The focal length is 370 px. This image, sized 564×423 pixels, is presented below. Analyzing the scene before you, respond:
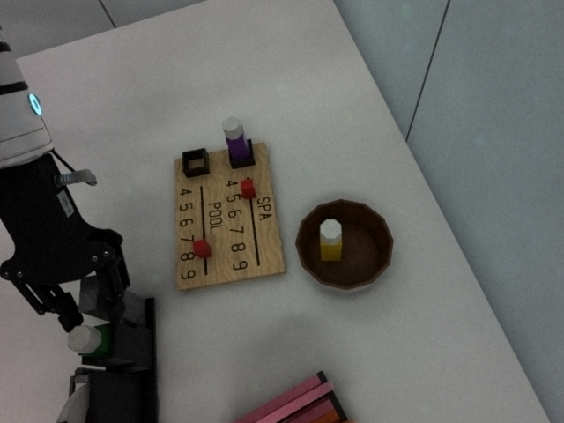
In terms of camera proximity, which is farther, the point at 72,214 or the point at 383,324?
the point at 383,324

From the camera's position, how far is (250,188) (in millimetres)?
413

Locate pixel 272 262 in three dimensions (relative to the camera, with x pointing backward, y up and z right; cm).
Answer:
(-39.9, -5.4, -1.0)

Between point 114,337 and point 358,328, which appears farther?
point 358,328

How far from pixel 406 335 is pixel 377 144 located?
22.4 cm

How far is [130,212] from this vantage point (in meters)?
0.458

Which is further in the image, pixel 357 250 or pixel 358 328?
pixel 357 250

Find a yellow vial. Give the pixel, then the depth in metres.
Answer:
(330, 244), 0.353 metres

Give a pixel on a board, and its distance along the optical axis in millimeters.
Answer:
[242,226], 421 millimeters

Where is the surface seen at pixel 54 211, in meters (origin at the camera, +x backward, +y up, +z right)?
(-0.260, 0.000, -0.162)

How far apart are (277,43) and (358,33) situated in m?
0.120

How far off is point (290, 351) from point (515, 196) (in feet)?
0.786

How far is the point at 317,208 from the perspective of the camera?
38.5cm

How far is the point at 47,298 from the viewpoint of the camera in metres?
0.294

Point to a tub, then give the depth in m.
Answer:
(360,254), 0.397 m

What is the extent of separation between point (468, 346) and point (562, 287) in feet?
0.381

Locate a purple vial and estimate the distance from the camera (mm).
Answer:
(238, 150), 432 mm

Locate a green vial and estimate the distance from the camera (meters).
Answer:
[85, 335], 0.289 meters

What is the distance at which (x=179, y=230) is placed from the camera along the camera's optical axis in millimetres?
428

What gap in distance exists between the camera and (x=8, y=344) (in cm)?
40.2

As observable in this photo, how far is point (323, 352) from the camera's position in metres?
0.364

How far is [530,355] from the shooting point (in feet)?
1.078
